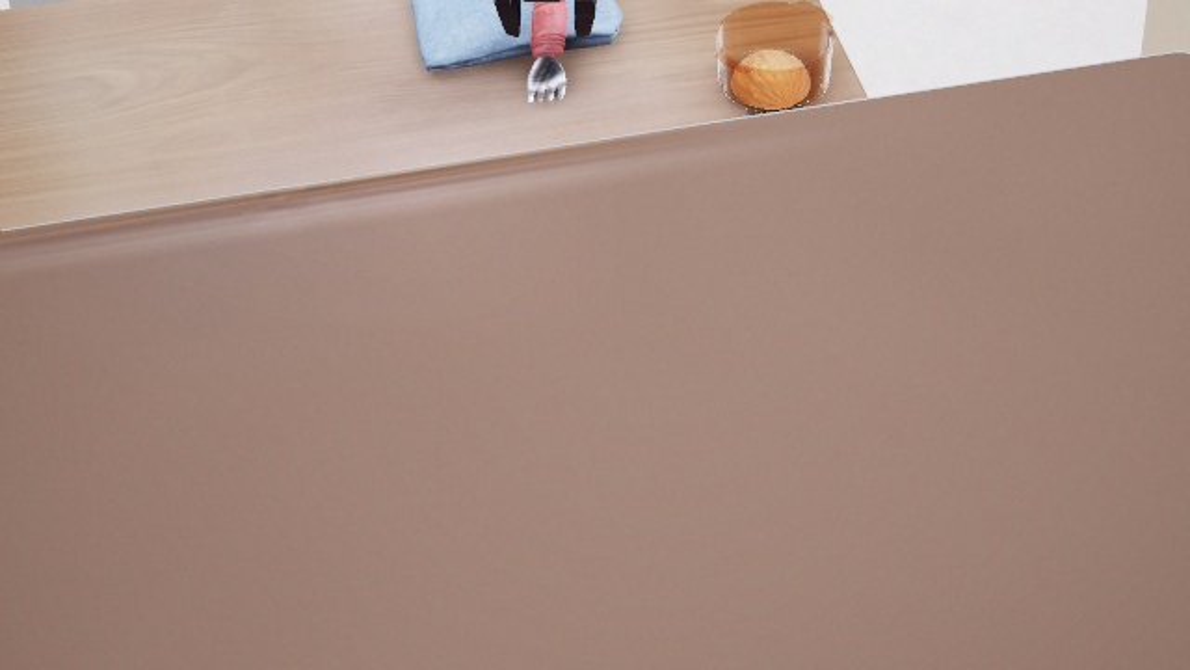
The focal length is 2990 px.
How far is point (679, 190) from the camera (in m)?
1.892
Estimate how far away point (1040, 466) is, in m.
1.700
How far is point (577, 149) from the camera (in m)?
1.925
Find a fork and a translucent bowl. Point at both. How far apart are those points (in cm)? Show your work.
Fork: pixel (549, 19), depth: about 216.9 cm
Translucent bowl: pixel (752, 34), depth: about 216.8 cm
Difference across the image: about 14.8 cm
Depth difference = 216.9 - 216.8 = 0.1 cm
Straight-line distance = sqrt(difference across the image^2 + depth difference^2) = sqrt(14.8^2 + 0.1^2) = 14.8 cm
